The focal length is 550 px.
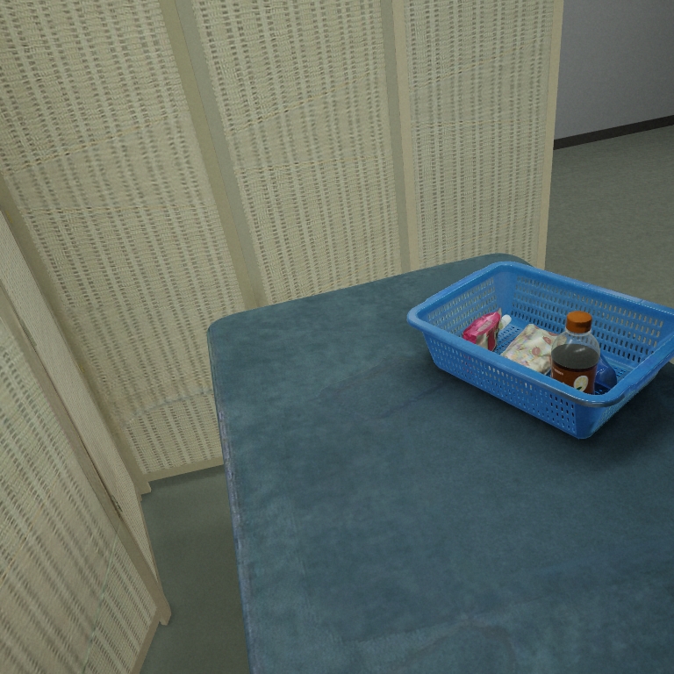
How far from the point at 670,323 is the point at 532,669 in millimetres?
527

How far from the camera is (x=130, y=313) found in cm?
149.5

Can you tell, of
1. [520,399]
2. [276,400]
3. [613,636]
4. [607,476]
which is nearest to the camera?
[613,636]

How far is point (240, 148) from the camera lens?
4.411 ft

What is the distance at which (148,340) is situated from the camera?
1545 mm

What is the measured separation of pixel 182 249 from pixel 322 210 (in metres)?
0.394

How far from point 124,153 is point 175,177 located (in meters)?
0.123

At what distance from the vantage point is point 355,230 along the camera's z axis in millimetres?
1602

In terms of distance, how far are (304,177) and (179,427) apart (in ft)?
2.807

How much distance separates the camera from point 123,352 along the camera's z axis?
1.552 m

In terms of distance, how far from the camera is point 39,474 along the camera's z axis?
0.978 m

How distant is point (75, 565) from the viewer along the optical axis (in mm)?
1068

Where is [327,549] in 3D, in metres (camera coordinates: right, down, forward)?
(-0.011, 0.254, 0.658)

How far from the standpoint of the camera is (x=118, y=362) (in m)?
1.567

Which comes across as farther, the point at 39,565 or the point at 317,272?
the point at 317,272

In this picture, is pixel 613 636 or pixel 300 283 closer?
pixel 613 636

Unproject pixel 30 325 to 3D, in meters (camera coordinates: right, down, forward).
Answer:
(-0.588, -0.023, 1.057)

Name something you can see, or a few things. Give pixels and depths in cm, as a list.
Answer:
- blue basket (640, 376): 68.7 cm
